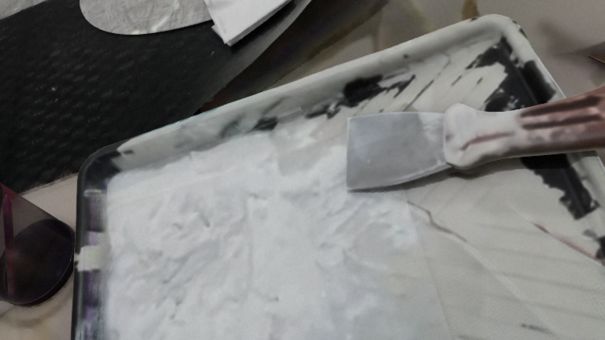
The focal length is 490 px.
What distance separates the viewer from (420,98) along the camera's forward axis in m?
0.376

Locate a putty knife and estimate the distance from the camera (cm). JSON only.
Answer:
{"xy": [404, 159], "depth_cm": 34.8}

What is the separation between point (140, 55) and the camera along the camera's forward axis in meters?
0.547

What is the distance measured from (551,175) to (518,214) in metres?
0.034

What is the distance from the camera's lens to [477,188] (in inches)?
12.96

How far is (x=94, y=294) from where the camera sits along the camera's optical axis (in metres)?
0.369

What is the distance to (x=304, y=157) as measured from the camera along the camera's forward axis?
1.268 feet

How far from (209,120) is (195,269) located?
0.399ft

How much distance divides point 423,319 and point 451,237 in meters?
0.057

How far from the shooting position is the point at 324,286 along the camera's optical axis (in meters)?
0.332

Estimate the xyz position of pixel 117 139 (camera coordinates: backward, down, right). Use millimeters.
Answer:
(-495, -31, -188)

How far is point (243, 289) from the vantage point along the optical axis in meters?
0.347

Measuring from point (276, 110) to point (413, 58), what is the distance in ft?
0.387

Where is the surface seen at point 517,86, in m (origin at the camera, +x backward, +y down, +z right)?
(-0.351, -0.060, 0.155)

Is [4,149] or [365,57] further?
[4,149]

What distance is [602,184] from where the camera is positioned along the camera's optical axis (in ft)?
0.953

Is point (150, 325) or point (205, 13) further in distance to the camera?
point (205, 13)

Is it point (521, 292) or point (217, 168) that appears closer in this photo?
point (521, 292)
